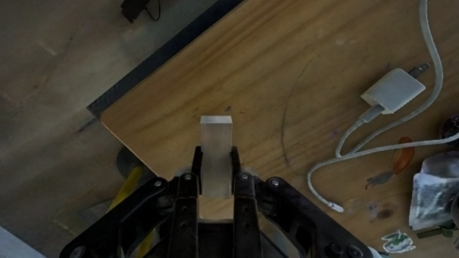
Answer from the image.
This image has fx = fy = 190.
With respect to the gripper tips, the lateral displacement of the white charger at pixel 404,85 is 15 centimeters right.
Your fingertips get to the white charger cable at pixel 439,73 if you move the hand 17 centimeters right, 7 centimeters up and 1 centimeter forward.
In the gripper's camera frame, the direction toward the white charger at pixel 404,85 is up.
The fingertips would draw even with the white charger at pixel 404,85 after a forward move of 1 centimeter.
